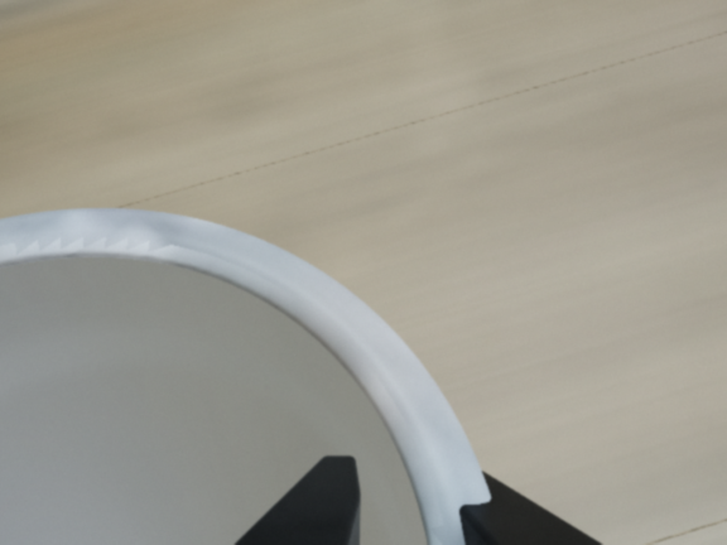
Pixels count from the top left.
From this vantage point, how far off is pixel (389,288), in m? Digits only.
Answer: 0.259
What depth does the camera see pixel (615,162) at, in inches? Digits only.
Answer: 10.9
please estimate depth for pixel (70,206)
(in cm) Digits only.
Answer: 28.9
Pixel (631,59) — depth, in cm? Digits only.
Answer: 30.2
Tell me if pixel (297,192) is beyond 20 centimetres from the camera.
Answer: yes
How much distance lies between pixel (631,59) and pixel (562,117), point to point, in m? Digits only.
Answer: 0.038
